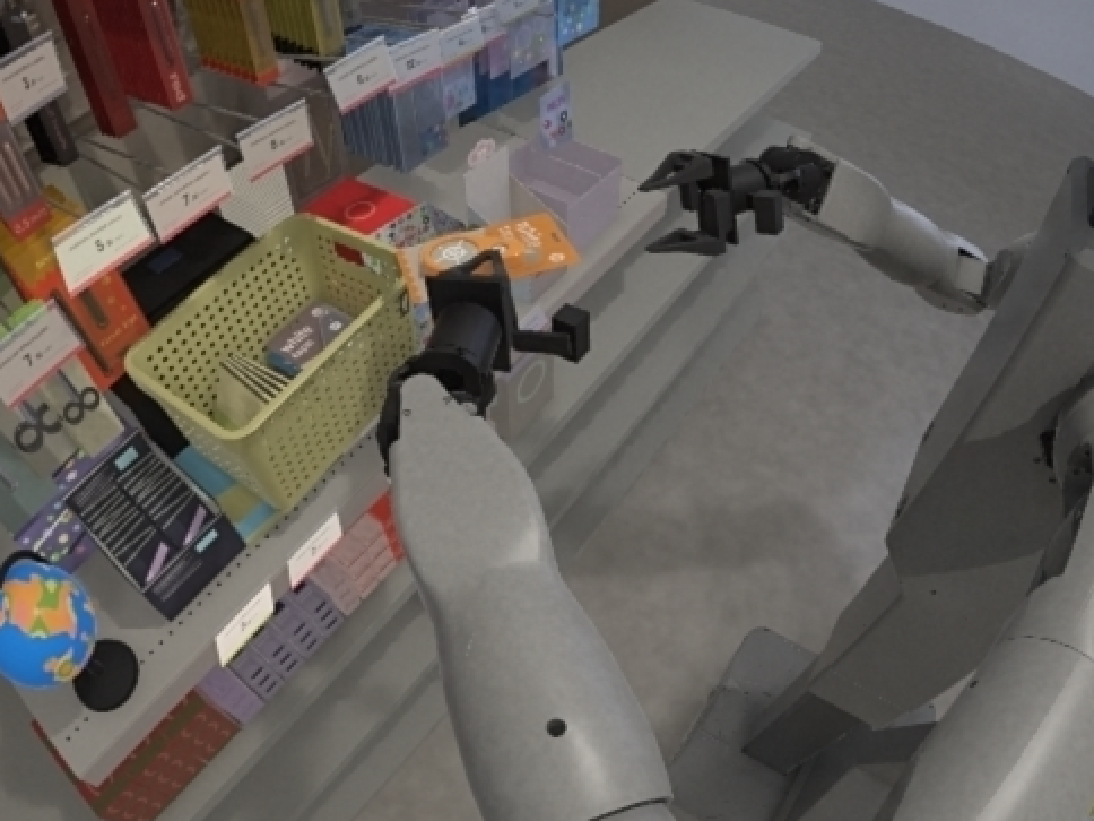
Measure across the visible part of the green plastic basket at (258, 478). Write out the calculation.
Real span ≈ 26.3 cm
Edges: (218, 271), (369, 422)
Apparent span = √((369 - 218)² + (422 - 271)²) = 214 px
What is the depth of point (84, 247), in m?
0.549
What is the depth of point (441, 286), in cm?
60.8
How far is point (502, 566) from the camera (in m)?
0.425
